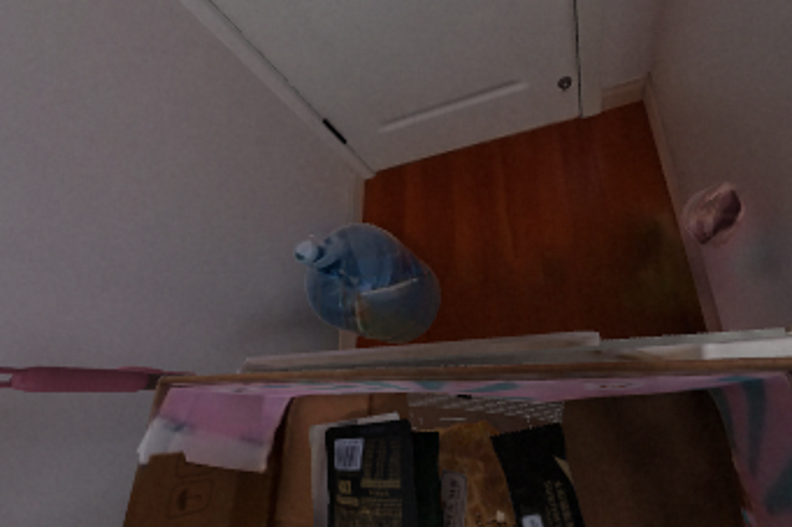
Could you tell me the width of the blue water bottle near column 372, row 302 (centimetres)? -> Approximately 26.4 cm
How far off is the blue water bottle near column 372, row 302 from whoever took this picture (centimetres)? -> Approximately 82.0 cm
